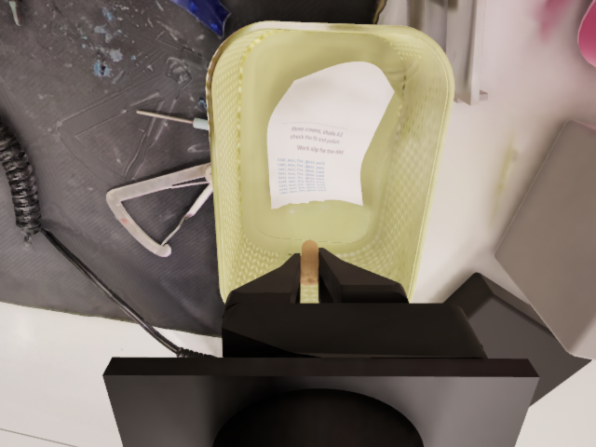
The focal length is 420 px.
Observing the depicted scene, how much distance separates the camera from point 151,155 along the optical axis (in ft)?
0.978

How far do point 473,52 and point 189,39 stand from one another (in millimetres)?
167

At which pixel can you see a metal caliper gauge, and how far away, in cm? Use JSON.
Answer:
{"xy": [190, 172], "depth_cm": 29.9}

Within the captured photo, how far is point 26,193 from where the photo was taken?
0.969ft

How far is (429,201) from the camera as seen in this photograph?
0.226m

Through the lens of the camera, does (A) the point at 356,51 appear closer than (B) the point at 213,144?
No

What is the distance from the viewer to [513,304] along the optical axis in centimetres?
33.0

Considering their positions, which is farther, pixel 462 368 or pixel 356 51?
pixel 356 51

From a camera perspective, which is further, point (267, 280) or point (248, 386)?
point (267, 280)

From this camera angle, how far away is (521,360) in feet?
0.338

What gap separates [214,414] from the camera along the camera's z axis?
0.105m

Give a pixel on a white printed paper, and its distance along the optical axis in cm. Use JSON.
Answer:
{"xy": [327, 130], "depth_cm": 25.6}

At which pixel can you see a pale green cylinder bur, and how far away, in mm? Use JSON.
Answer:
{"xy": [202, 125], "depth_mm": 281}

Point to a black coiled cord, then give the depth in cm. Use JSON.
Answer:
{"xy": [13, 156], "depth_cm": 28.5}

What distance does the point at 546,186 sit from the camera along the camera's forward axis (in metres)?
0.293

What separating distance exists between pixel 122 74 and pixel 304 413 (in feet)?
0.830

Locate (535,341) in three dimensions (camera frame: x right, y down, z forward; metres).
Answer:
(0.189, 0.094, 0.337)

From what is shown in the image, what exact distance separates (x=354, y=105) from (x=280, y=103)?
0.145 feet

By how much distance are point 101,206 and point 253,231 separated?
0.115 metres

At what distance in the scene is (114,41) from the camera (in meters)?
0.264

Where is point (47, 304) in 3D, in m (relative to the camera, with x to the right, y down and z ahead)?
(-0.212, 0.069, 0.359)
